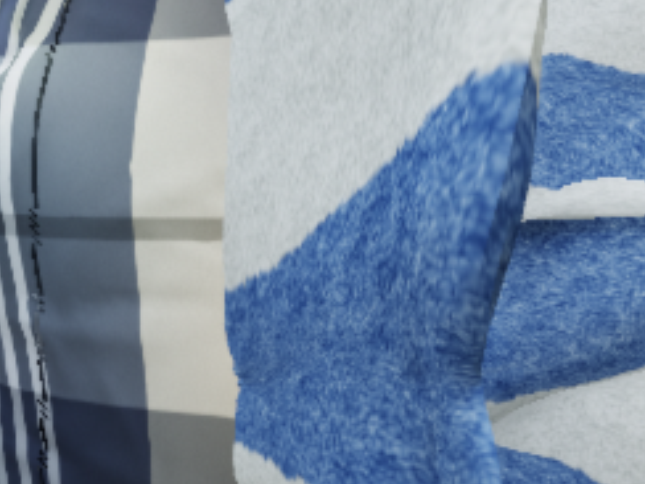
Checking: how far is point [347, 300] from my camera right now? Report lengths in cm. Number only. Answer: 20.0
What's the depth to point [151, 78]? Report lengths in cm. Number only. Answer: 46.7
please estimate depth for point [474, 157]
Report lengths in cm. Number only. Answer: 14.8
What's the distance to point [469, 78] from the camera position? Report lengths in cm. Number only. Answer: 15.1
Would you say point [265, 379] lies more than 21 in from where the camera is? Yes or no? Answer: no
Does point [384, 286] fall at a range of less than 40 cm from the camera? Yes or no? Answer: yes
